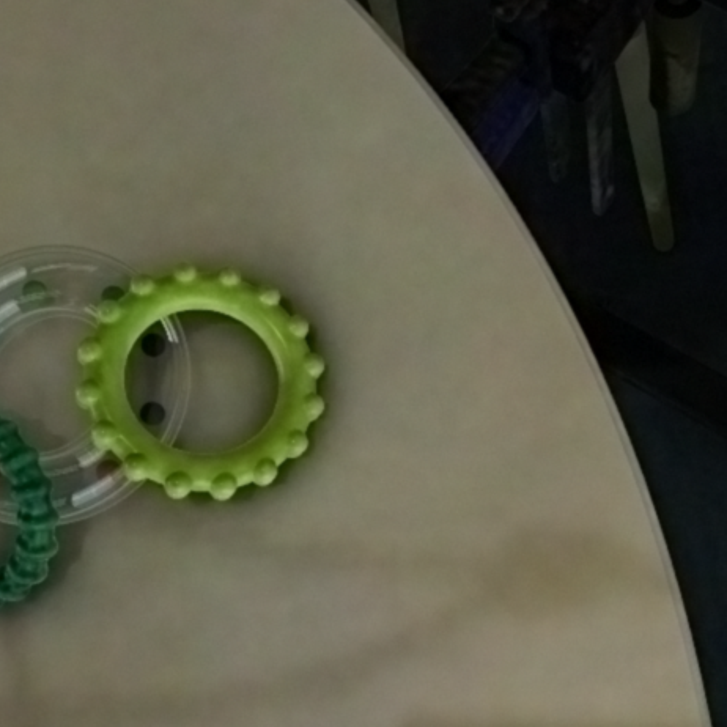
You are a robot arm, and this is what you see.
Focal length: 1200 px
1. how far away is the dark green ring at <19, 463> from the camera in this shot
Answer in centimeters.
It's about 33.2 cm away.
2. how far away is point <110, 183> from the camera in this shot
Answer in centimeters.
It's about 39.2 cm away.
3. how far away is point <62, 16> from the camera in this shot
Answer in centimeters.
It's about 41.5 cm away.
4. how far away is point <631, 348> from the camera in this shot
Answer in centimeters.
It's about 126.2 cm away.
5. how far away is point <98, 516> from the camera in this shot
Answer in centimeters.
It's about 35.9 cm away.
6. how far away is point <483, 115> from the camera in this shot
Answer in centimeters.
It's about 48.4 cm away.
